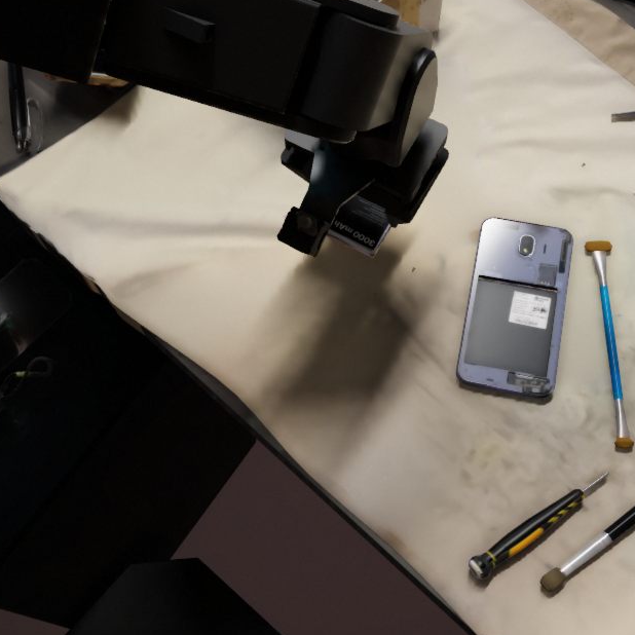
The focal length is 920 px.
What is the direct line distance between the yellow black screwdriver at pixel (543, 520) and the point at (322, 266), in m? No need to be exact.
=> Approx. 0.28 m
camera to the point at (295, 52) distance pls
[m] No need to be exact.
=> Approx. 0.49 m
For the blue handled brush at pixel (597, 248) and the black handled brush at pixel (550, 580), whose distance to the camera is larger?
=> The blue handled brush
